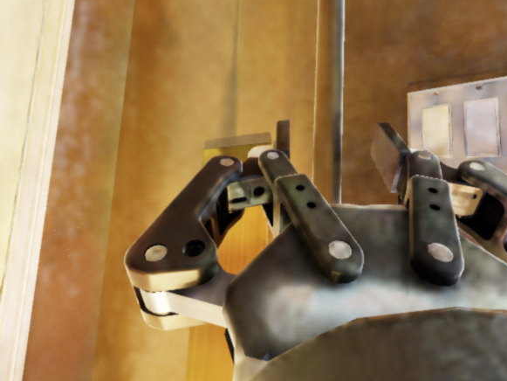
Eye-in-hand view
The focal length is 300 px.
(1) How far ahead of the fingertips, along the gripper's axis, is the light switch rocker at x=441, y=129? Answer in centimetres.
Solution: 17.6
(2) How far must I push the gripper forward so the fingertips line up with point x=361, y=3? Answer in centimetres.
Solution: 36.6
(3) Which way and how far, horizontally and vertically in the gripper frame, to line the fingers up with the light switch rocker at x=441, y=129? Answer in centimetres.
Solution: right 16.5 and down 8.0
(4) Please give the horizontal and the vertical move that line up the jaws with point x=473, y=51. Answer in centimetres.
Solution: right 20.1 and up 0.4
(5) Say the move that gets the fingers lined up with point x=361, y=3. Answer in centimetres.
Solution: right 9.4 and up 4.8
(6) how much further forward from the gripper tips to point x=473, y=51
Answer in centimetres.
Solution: 22.0
